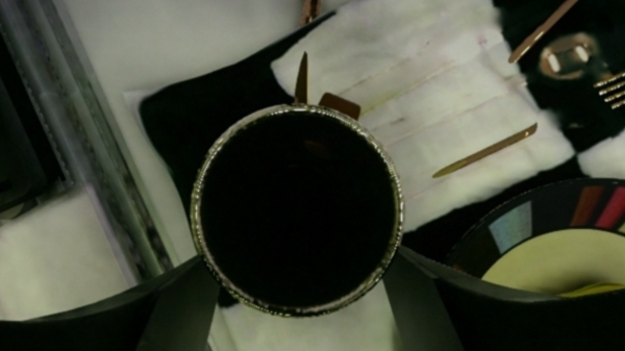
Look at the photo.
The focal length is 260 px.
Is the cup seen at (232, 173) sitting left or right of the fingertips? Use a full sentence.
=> With the gripper as reference, the cup seen at (232, 173) sits to the left.
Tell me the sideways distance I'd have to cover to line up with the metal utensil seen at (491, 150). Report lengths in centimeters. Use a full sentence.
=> Relative to the jaws, the side-to-side position of the metal utensil seen at (491, 150) is 13.2 centimeters right.
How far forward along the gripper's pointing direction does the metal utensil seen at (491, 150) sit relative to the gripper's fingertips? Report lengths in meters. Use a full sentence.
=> In the gripper's forward direction, the gap from the tips to the metal utensil seen at (491, 150) measures 0.057 meters.
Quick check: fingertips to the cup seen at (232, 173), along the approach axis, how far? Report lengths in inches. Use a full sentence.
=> Moving straight along its axis, the tool tip reaches the level of the cup seen at (232, 173) after 0.3 inches.
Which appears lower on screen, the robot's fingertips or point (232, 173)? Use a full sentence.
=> The robot's fingertips are lower in the image.
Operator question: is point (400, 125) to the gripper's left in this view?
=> no
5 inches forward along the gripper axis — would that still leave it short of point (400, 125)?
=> no
